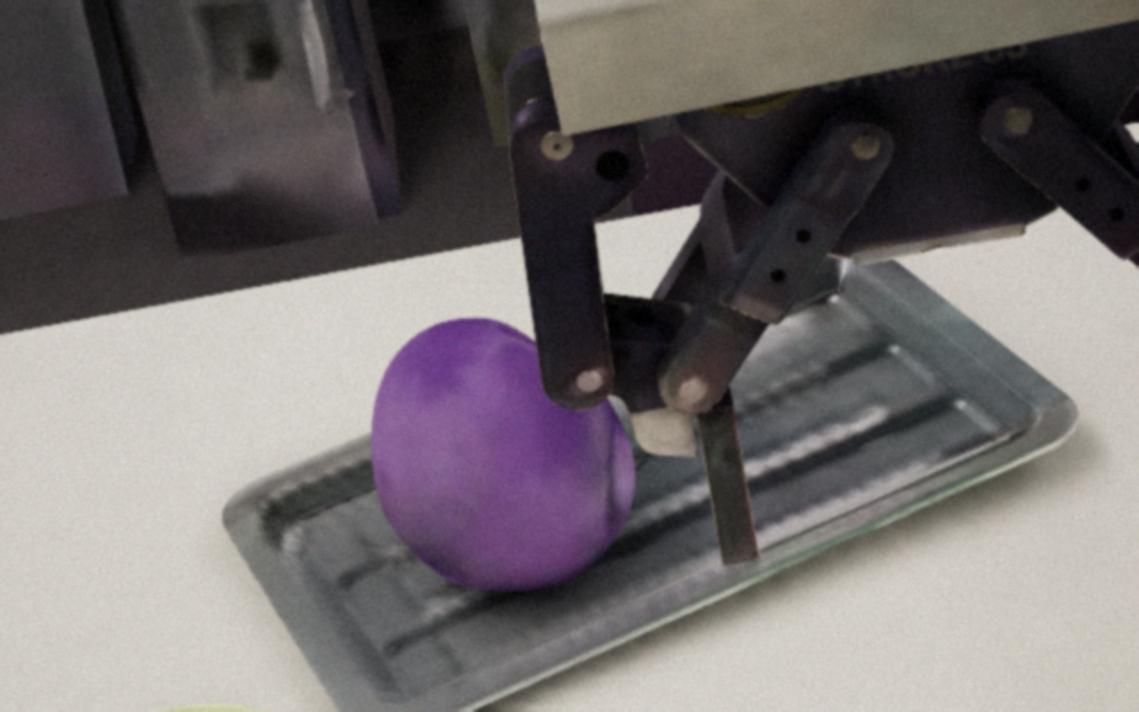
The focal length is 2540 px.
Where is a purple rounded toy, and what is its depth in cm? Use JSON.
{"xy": [458, 461], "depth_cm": 68.1}
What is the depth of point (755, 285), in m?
0.436
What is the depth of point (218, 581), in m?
0.757
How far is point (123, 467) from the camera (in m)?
0.822
